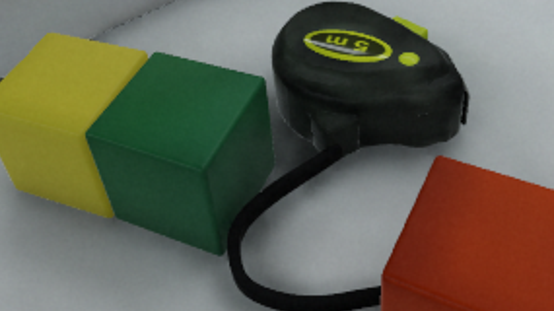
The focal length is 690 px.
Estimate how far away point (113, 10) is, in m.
0.371
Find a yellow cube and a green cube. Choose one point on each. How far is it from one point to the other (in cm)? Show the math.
Yellow cube: at (74, 69), depth ≈ 27.4 cm
Green cube: at (173, 156), depth ≈ 23.2 cm
Difference across the image ≈ 5.2 cm
Depth difference = 27.4 - 23.2 = 4.2 cm
Distance = √(difference across the image² + depth difference²) = √(5.2² + 4.2²) = 6.7 cm
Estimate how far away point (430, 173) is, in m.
0.214
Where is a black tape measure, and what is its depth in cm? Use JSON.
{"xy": [331, 65], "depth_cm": 27.7}
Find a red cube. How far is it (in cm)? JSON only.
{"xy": [479, 306], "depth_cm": 18.0}
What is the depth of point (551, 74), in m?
0.312
